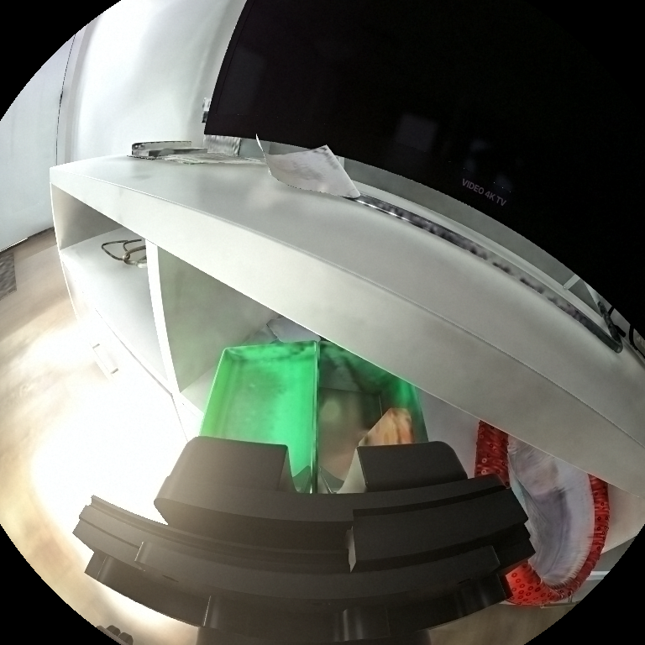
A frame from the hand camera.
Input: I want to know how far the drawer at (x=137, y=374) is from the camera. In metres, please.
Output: The depth is 0.31 m.
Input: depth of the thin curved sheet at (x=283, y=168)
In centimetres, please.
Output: Approximately 25 cm.
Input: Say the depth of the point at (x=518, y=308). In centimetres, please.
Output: Roughly 13 cm.
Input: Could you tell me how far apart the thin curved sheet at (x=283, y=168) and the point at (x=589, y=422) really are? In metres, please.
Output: Just about 0.33 m.
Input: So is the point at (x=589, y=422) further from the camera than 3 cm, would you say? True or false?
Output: True.
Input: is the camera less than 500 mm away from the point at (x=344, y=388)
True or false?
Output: True.
